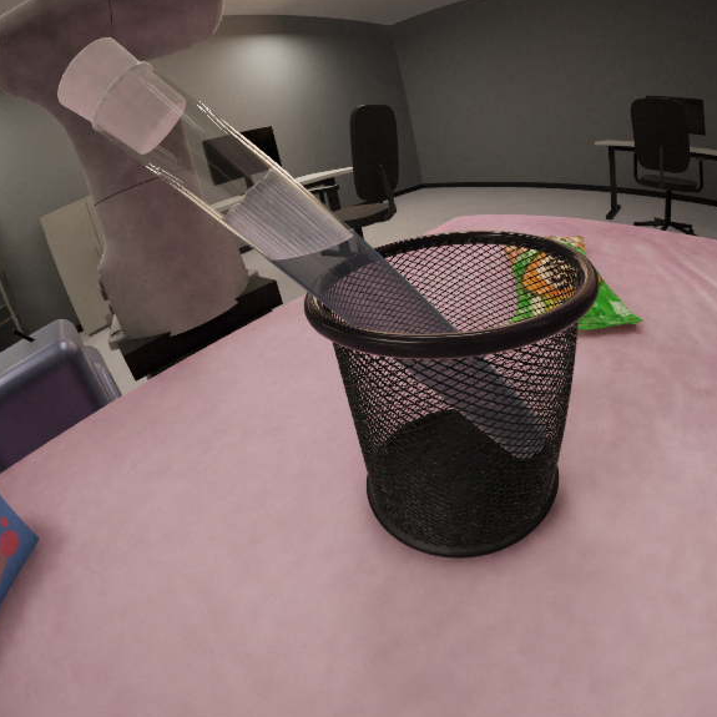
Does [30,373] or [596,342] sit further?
[30,373]

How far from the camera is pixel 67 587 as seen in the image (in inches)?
5.03

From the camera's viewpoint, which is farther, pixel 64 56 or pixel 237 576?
pixel 64 56

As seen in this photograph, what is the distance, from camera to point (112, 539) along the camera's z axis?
0.511ft

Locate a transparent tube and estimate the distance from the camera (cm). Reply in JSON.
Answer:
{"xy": [153, 100], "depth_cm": 6.0}

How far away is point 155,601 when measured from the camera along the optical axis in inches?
4.92

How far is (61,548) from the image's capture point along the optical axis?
150 mm

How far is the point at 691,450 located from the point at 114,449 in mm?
338

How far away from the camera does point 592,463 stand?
14.7 cm

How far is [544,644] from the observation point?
9.0 centimetres

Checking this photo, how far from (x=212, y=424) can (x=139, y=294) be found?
16.7 centimetres

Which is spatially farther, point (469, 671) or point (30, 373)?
point (30, 373)

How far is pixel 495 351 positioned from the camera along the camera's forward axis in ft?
0.250

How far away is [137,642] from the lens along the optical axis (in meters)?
0.107

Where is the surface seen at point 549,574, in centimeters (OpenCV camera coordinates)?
(6.8, 7.7, 11.1)

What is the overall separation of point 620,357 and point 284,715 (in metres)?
0.248

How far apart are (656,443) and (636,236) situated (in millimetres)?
372

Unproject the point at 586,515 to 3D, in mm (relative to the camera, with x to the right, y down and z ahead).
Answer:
(91, 63, 127)
